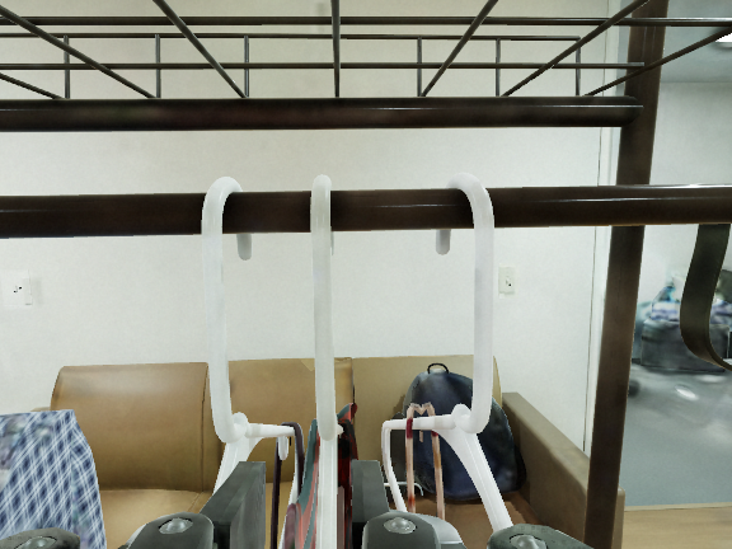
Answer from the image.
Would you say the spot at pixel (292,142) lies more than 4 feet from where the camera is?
yes

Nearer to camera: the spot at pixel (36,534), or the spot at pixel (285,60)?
The spot at pixel (36,534) is closer.

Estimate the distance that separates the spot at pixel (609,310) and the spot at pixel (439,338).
Best guess: 5.6 feet.

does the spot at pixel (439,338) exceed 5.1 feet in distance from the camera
yes

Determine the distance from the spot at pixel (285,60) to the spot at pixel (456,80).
2.3 feet or so.

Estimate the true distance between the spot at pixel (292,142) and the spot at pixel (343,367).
My estimate is 3.1 feet.

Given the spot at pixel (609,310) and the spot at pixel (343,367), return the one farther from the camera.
It would be the spot at pixel (343,367).

